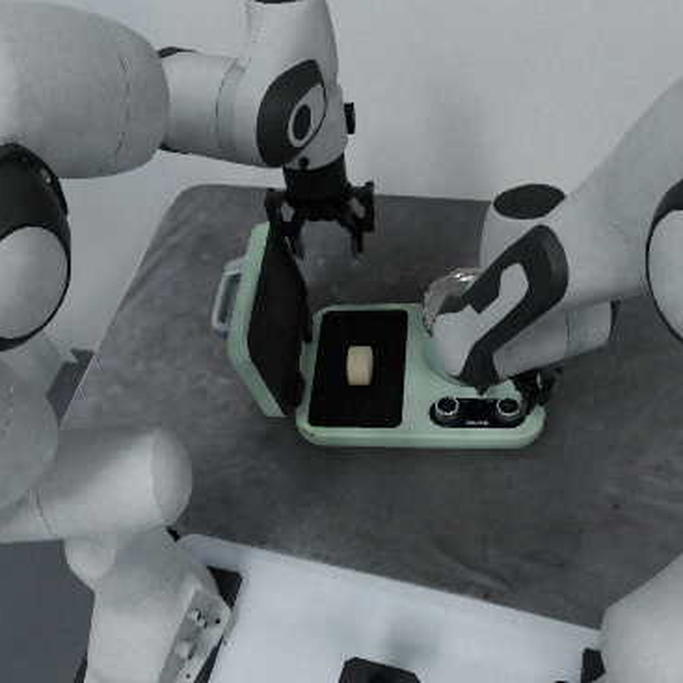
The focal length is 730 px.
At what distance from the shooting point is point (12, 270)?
0.40 meters

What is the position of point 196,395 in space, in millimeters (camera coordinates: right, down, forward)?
(-245, 95, 1213)

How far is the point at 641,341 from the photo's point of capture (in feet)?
3.87

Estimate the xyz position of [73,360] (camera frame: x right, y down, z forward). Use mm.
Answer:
(-862, 68, 2310)

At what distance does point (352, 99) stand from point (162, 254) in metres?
0.45

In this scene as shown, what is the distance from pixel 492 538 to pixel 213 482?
0.42 meters

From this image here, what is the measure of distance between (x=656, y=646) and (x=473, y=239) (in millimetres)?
954

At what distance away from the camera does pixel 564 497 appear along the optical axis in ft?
3.34

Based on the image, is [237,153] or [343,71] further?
[343,71]

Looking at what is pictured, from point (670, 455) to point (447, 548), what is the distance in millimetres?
343

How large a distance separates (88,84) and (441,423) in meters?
0.71

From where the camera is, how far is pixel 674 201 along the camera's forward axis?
1.199 ft

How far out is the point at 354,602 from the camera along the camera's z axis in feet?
3.10

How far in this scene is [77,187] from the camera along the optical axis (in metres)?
1.70

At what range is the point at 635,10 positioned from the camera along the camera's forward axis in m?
1.14

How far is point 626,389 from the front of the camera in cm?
112.5

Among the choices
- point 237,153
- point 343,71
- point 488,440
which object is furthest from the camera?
point 343,71

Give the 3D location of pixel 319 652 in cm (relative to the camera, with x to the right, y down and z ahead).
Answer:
(-2.9, 40.5, 90.2)

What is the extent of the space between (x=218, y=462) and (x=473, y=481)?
389mm

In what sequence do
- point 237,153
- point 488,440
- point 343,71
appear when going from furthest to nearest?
point 343,71 → point 488,440 → point 237,153

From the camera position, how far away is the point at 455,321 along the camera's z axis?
71.7 centimetres
